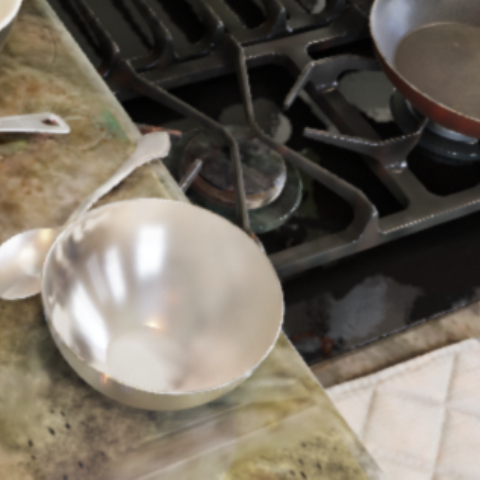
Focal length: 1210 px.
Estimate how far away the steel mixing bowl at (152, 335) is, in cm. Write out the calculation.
Actual span ≈ 12.2 cm
Edge pixels: (42, 304), (282, 304)
Apparent span = 282 − 42 = 240 px
Depth = focal length × actual span ÷ apparent span = 1210 × 12.2 ÷ 240 = 61.5 cm
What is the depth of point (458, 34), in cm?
104.9
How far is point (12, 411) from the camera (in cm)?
61.8
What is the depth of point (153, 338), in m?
0.657
